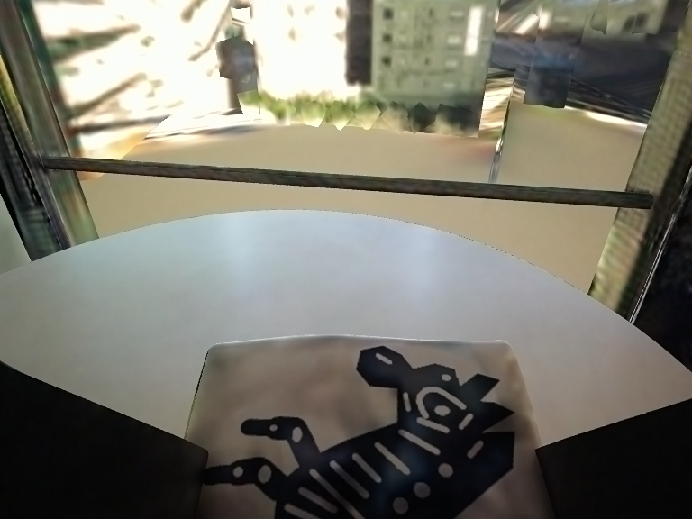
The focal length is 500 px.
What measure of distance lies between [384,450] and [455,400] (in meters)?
0.020

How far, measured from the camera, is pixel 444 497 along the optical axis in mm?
93

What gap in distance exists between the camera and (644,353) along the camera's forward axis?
1.721ft

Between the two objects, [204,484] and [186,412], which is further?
[186,412]

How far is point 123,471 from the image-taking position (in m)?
0.065

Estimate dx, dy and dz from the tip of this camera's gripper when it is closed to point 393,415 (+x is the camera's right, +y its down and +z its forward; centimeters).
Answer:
(0.6, -1.1, 0.3)

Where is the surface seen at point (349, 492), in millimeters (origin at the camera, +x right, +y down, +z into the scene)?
(1, 44, 94)

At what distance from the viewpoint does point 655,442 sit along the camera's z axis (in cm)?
6.3

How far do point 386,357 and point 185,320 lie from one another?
0.494m

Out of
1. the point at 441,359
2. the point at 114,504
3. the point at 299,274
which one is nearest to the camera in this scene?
the point at 114,504

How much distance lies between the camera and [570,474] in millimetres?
84

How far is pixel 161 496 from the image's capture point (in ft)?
0.253

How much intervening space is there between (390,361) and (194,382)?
424 millimetres

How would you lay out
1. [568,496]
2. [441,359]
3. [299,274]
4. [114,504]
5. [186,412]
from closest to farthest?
1. [114,504]
2. [568,496]
3. [441,359]
4. [186,412]
5. [299,274]

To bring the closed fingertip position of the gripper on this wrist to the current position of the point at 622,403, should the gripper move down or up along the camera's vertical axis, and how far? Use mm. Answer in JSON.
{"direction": "down", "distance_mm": 93}

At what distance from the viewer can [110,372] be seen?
1.662 feet

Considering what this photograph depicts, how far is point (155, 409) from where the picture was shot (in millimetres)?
469

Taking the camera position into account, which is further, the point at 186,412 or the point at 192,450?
the point at 186,412

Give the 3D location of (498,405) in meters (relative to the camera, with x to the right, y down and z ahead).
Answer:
(0.033, 0.032, 0.108)

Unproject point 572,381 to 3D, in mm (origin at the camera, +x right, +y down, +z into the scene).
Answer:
(225, 121, 494)

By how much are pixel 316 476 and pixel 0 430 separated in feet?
0.211

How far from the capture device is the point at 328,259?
0.666 m

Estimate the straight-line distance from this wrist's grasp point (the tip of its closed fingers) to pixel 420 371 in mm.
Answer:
25

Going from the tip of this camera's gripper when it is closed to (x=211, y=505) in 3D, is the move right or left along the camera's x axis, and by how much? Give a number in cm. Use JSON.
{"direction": "left", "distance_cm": 2.9}

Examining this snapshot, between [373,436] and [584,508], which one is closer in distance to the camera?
[584,508]

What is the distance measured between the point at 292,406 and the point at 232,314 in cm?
48.6

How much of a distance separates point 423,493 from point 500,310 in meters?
0.516
